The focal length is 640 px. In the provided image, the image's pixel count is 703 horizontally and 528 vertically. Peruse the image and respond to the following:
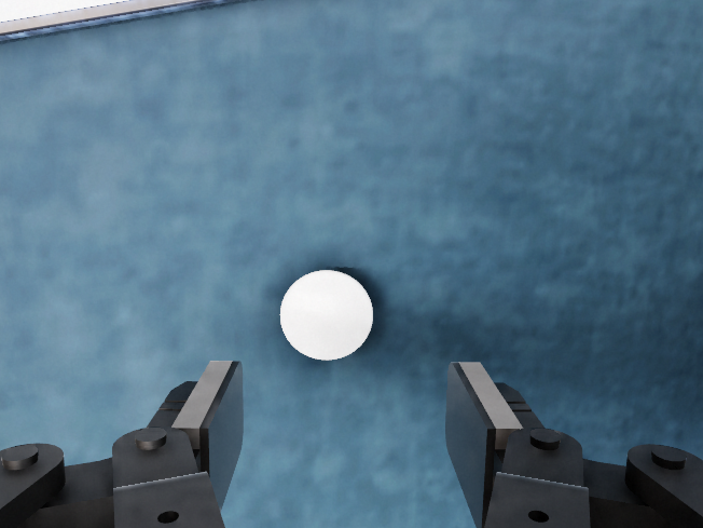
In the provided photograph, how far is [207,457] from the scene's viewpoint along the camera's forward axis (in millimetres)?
115

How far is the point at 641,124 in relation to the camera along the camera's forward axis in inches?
7.73

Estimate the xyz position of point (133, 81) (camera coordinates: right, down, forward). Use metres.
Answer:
(-0.065, -0.054, 0.191)

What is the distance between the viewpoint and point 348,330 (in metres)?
0.196

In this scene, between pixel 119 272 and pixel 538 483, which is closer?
pixel 538 483

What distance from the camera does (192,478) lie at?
0.284ft

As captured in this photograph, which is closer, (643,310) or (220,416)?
(220,416)

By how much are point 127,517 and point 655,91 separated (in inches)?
7.35

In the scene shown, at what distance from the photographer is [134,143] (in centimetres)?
19.5

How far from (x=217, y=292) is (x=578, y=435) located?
13.0cm

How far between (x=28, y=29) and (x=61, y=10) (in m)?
0.011

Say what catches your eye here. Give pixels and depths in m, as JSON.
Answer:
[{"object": "white disc", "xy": [320, 325], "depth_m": 0.195}]

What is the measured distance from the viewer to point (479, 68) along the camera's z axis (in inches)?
7.56

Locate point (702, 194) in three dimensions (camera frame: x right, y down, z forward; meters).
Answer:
(0.111, -0.022, 0.201)

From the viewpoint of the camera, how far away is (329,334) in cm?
19.6

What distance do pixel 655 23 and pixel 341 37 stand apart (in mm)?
94

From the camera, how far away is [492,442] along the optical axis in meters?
0.116

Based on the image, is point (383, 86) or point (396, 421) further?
point (396, 421)
